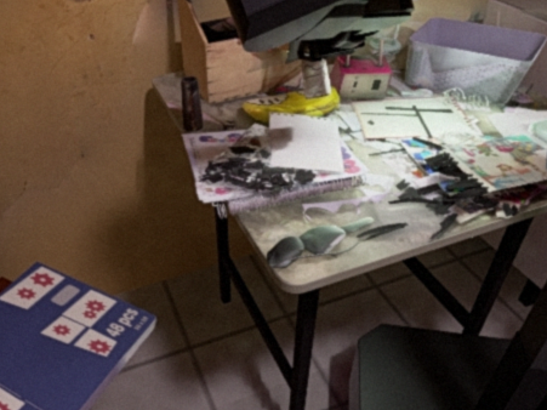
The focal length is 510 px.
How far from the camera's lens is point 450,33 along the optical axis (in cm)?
132.2

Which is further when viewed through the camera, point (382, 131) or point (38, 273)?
point (382, 131)

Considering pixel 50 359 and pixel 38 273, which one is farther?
pixel 38 273

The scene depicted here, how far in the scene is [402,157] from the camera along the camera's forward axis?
102.8 centimetres

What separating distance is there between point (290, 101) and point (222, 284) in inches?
30.35

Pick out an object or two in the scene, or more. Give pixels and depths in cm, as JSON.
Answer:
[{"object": "printed sheets", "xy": [212, 147], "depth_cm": 99.9}, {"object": "plastic basket", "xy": [502, 69], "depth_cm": 114.4}, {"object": "spiral notebook", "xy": [319, 188], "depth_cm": 92.7}, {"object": "blue printed box", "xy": [36, 359], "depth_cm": 74.9}]

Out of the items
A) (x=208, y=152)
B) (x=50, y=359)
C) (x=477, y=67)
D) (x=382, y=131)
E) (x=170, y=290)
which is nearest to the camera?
(x=50, y=359)

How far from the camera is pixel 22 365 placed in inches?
29.10

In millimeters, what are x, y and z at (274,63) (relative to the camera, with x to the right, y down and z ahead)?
(-2, -329, 1200)

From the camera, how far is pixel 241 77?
1.18 meters

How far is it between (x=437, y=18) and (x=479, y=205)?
0.61 metres

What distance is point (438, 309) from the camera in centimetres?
177.4

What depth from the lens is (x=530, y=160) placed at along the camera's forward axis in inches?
39.25

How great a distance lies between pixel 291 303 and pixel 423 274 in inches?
17.63

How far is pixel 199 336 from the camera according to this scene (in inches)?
64.66

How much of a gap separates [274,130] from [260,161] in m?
0.13

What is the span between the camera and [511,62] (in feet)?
3.70

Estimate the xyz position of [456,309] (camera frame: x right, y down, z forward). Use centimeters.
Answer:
(49.3, 28.8, 147.1)
